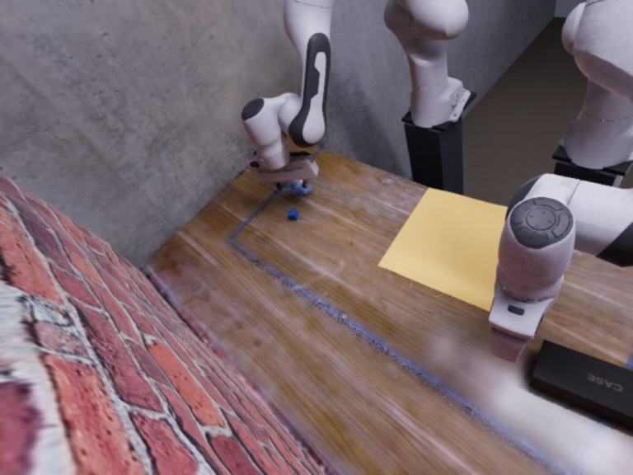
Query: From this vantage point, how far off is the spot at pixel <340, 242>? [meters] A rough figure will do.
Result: 1.1
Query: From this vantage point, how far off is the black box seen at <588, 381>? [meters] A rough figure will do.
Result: 0.7
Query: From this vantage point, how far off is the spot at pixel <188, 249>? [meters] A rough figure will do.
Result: 1.3
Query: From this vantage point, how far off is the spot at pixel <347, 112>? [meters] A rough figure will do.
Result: 1.7
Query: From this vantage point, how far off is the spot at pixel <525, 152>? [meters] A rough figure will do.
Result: 2.2
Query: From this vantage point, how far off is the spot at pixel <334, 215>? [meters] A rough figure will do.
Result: 1.2
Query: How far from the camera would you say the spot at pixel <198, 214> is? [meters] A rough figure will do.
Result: 1.4
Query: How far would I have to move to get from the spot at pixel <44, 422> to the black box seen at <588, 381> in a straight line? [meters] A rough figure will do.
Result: 0.8
